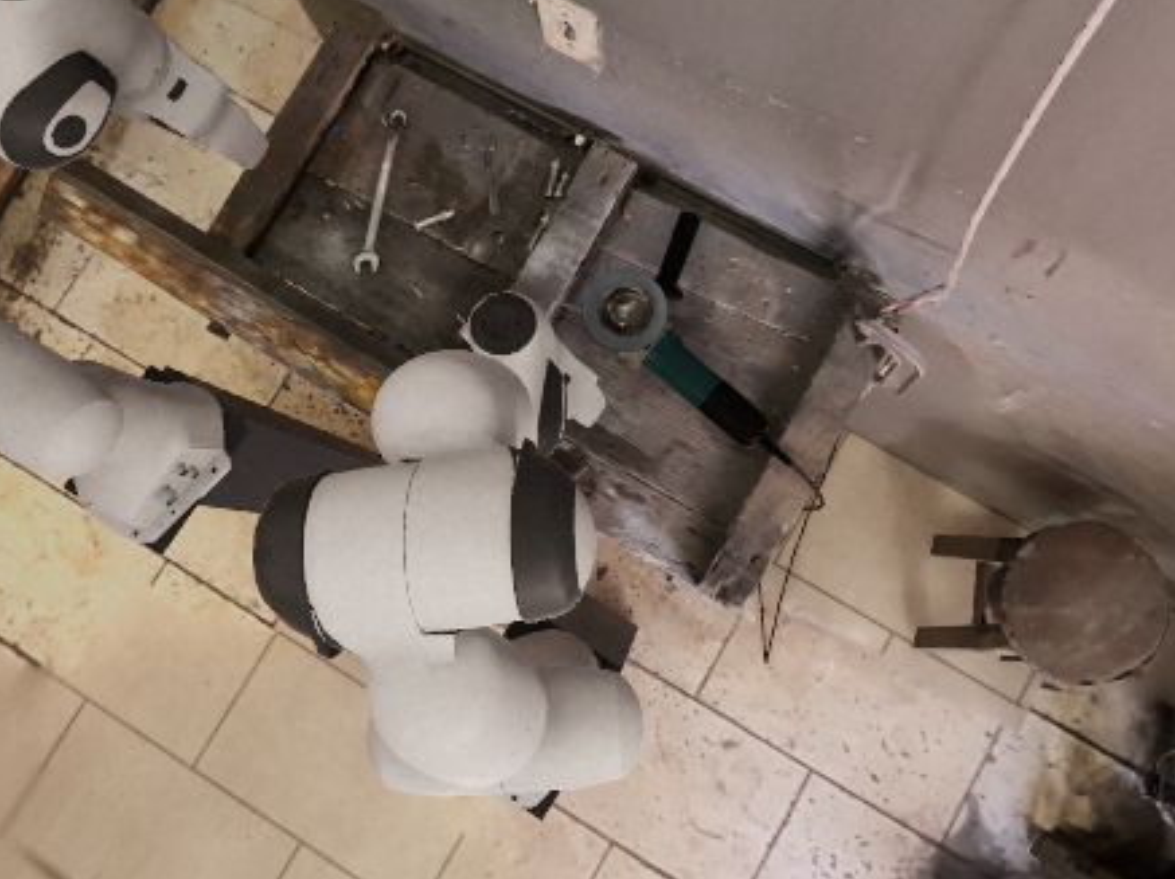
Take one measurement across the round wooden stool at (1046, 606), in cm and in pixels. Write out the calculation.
Physical size: about 23.8 cm
Opposite edges: (1034, 669), (1062, 524)
Apparent size = sqrt((1062 - 1034)^2 + (669 - 524)^2) = 148 px
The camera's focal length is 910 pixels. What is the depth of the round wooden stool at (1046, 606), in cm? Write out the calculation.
Distance = focal length * physical size / apparent size = 910 * 23.8 / 148 = 146.3 cm
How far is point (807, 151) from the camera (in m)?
1.039
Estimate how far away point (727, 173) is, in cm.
120.0
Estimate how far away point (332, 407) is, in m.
2.144
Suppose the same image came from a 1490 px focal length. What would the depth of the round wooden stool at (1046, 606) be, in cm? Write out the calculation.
Distance = focal length * physical size / apparent size = 1490 * 23.8 / 148 = 239.6 cm
